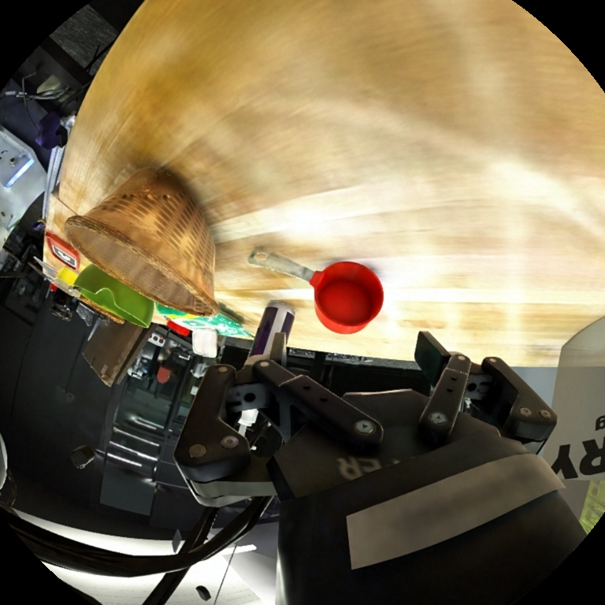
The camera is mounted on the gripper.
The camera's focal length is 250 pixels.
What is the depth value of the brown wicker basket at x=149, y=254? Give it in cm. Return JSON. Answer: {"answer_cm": 14.0}
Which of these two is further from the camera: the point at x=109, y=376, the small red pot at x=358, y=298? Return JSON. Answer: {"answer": "point at x=109, y=376"}
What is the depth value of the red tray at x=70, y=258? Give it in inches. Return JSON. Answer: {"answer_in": 19.6}
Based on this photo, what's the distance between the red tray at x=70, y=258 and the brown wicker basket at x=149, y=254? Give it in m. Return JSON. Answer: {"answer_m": 0.669}
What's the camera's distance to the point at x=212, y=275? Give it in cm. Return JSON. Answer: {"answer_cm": 25.1}
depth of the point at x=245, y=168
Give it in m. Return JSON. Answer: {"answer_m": 0.158}
